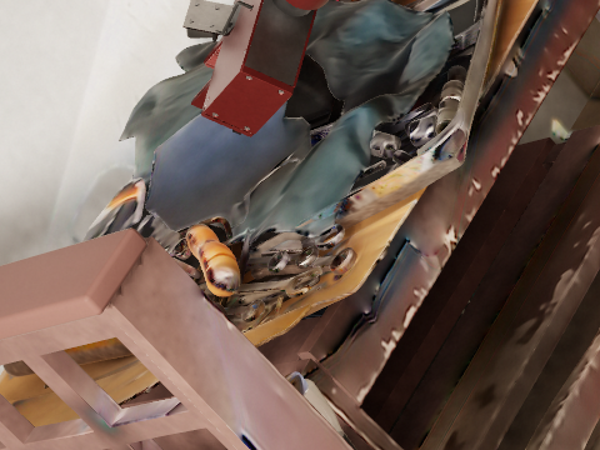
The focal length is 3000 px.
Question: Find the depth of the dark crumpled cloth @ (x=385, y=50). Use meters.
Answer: 2.89

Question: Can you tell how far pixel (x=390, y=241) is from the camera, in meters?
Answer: 2.66

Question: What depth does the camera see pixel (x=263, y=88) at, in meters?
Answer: 2.22

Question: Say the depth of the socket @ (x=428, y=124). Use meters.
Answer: 2.70

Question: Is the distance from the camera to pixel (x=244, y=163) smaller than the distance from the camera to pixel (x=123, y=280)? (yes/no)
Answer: No.

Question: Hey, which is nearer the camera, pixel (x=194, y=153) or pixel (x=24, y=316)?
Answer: pixel (x=24, y=316)

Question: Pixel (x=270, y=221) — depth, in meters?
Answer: 2.74

